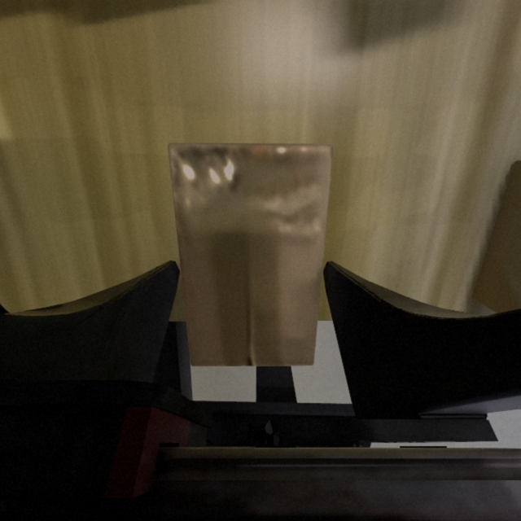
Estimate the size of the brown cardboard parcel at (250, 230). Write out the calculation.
Physical span ≈ 13.7 cm
Opposite edges: (250, 143), (250, 366)
Apparent span = 366 - 143 = 223 px
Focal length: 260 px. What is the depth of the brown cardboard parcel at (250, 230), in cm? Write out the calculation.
Depth = focal length · physical span / apparent span = 260 · 13.7 / 223 = 16.0 cm
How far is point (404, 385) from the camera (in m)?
0.08
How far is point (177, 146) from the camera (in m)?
0.13
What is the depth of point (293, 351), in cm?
17.2
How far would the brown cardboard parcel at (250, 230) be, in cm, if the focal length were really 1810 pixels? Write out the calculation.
Depth = focal length · physical span / apparent span = 1810 · 13.7 / 223 = 111.2 cm
